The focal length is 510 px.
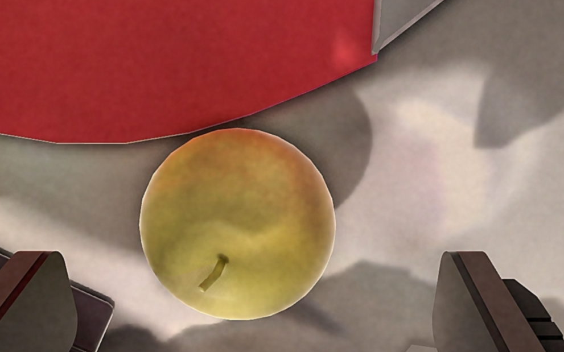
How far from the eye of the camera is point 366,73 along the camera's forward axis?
13.3cm

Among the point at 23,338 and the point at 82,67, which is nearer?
the point at 23,338

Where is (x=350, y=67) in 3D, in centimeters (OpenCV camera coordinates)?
(1.7, -2.7, 12.7)

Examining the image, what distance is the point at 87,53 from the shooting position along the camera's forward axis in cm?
12.6

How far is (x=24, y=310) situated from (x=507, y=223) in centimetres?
13.0

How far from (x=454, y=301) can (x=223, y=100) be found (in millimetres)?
74

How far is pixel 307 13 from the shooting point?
122 mm

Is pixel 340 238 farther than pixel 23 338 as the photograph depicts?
Yes

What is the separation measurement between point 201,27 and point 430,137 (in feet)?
0.222

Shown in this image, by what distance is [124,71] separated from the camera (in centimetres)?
12.8

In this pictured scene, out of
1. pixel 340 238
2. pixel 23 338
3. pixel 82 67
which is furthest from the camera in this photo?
pixel 340 238

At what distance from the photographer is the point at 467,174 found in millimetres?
146

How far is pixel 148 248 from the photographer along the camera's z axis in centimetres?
11.5

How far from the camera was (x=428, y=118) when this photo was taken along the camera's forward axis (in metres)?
0.138

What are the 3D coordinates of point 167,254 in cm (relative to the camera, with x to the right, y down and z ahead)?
(-2.5, 1.7, 11.1)

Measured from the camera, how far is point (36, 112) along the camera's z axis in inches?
5.23
